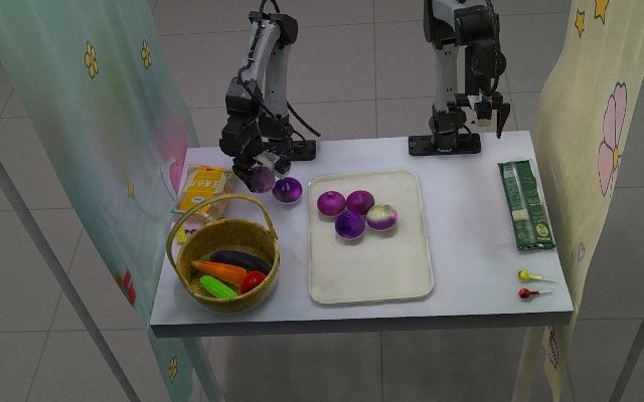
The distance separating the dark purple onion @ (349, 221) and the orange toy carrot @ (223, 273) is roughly 0.3 m.
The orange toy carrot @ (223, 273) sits 1.8 m from the camera.
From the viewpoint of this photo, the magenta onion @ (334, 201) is 1.9 m away.
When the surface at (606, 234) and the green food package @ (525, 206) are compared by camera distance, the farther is the surface at (606, 234).
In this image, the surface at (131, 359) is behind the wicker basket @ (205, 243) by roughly 0.7 m.
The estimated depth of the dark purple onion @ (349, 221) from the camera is 1.8 m.
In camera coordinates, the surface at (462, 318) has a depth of 1.7 m.
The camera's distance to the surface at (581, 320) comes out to 2.5 m.
